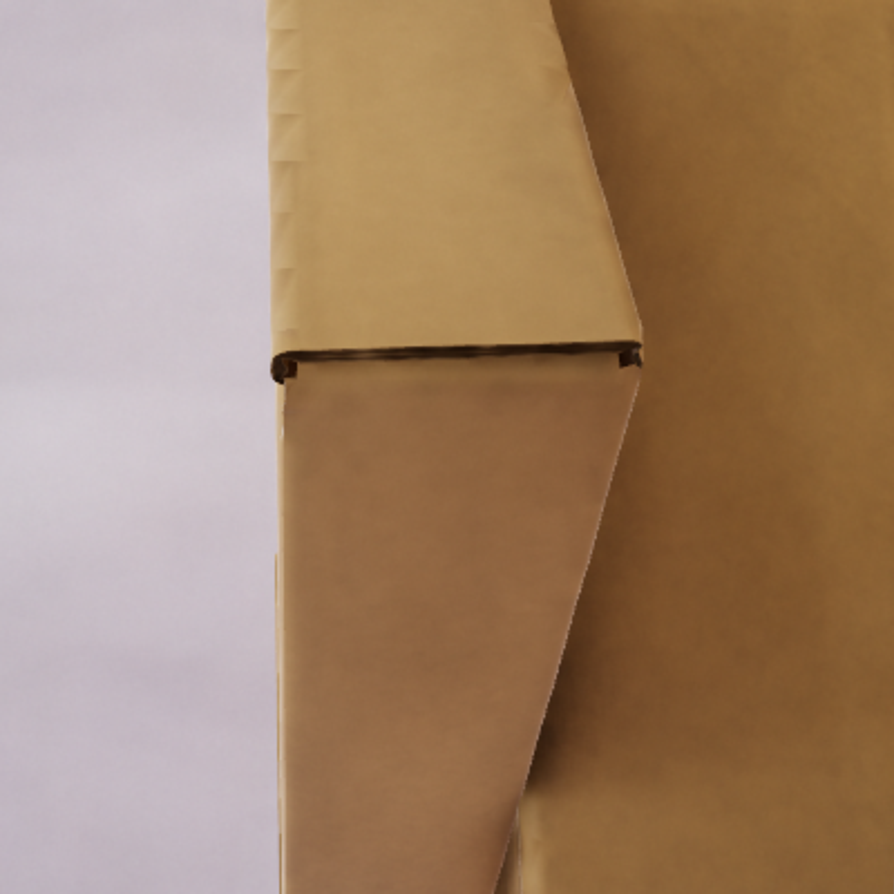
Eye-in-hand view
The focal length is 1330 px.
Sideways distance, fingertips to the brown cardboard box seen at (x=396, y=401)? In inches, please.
0.1 in to the left

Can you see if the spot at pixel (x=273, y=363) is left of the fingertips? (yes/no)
Yes

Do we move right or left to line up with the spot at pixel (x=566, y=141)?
Right

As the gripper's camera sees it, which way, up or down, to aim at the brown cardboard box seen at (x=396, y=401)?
Up

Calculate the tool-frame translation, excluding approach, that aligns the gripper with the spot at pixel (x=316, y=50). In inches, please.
0.4 in to the left, 1.8 in up

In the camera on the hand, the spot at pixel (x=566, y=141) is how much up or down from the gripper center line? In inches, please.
1.4 in up

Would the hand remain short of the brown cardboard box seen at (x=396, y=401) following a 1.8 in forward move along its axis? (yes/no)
No

